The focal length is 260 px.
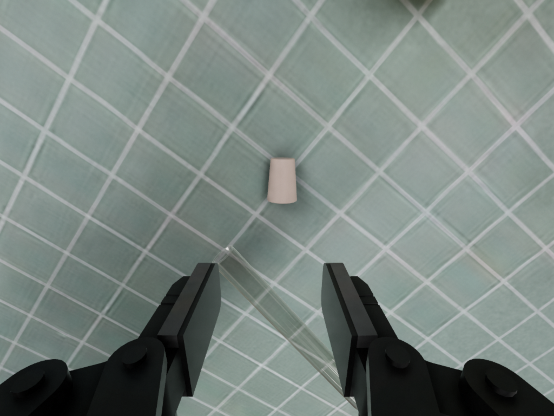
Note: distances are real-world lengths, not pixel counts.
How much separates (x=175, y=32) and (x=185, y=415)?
331 mm

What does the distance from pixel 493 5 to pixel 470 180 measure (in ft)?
0.326

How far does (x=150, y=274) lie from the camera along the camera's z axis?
204 millimetres

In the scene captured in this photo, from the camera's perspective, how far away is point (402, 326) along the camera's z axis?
0.724 ft

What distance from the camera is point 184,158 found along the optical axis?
17.3cm

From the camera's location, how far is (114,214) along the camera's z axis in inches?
7.35

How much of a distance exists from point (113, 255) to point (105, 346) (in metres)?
0.096

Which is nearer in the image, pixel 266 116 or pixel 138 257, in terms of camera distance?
pixel 266 116

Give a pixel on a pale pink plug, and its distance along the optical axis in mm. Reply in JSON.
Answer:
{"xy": [277, 194], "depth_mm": 162}

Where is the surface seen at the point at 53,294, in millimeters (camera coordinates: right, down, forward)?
(-182, 70, 211)

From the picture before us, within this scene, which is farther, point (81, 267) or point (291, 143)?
point (81, 267)

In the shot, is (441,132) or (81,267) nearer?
(441,132)

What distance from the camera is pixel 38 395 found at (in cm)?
5.0

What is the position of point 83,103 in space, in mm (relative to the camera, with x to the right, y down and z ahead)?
(-121, -65, 161)

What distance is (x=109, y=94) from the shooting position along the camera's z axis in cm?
16.0

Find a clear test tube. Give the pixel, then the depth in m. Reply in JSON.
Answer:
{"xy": [305, 337], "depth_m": 0.203}

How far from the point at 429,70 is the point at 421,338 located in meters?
0.210

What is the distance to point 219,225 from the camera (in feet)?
0.621

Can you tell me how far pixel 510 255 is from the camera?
0.645 feet
